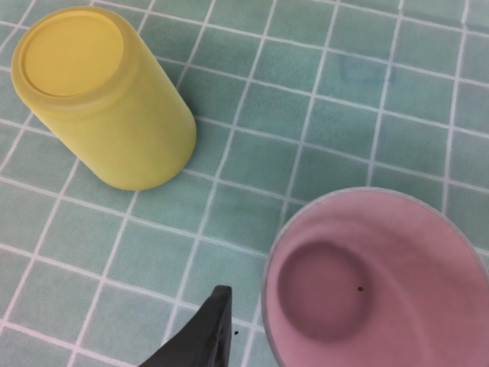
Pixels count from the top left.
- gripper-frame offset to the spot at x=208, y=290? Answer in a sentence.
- Shift 7.0 centimeters to the left, 2.8 centimeters down and 5.8 centimeters forward.
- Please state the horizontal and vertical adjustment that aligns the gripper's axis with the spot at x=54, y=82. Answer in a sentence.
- In the gripper's frame, pointing the fingers straight at the spot at x=54, y=82 calls for a shift of 12.6 centimeters to the left and 8.5 centimeters up.
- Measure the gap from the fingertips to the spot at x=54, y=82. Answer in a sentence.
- I'd put it at 15.4 centimeters.
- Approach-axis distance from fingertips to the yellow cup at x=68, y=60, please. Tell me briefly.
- Roughly 2.9 centimeters ahead of the tips.
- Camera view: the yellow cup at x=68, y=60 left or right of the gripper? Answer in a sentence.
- That's left.
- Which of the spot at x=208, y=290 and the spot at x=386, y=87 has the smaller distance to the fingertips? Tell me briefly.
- Looks like the spot at x=208, y=290.
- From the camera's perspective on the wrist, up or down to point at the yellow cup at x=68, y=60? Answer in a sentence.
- Move the hand up.
